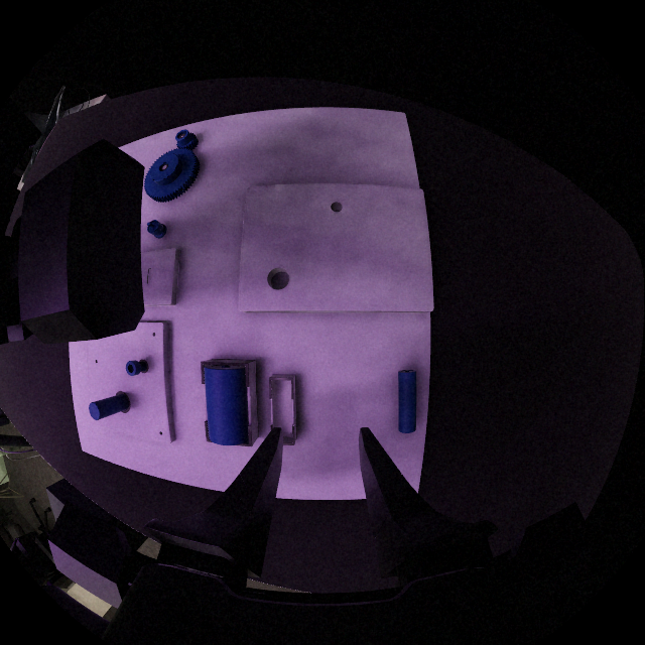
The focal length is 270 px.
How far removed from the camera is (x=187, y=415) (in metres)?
0.205

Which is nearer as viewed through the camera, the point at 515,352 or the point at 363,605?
the point at 363,605

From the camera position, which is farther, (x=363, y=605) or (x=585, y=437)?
(x=585, y=437)

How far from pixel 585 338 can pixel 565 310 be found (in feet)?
0.175

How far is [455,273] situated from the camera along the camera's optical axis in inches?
8.34

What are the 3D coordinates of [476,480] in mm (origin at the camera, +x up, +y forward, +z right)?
(-160, 205, 156)

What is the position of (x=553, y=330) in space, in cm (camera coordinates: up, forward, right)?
(-0.8, 21.0, 24.8)

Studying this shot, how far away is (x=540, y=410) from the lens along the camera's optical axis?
0.679ft

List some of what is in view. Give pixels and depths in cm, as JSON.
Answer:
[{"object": "thin blue rod", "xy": [409, 423], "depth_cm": 18.8}, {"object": "large blue cylinder", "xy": [217, 382], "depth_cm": 17.3}]

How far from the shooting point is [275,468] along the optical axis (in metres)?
0.106

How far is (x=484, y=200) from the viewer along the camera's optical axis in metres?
0.215

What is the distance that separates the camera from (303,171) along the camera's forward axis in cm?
21.2

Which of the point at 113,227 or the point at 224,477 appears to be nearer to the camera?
the point at 113,227

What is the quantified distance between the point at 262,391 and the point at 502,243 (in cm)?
26.2

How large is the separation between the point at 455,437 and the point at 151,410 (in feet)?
0.909

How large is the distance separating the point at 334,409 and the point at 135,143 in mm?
376

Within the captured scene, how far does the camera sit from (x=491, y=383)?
0.686 ft

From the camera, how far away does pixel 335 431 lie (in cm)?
20.3
